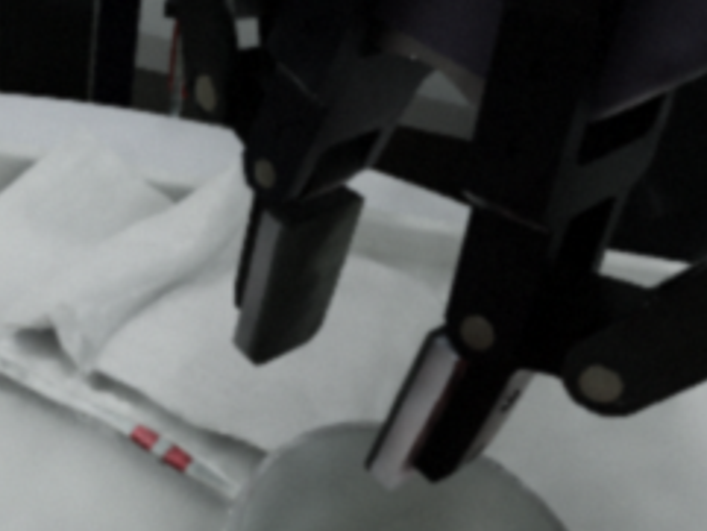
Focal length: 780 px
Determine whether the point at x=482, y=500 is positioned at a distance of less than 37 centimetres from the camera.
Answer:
Yep
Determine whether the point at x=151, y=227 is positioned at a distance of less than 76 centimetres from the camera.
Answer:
Yep
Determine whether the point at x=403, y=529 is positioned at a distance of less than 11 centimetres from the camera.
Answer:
Nope
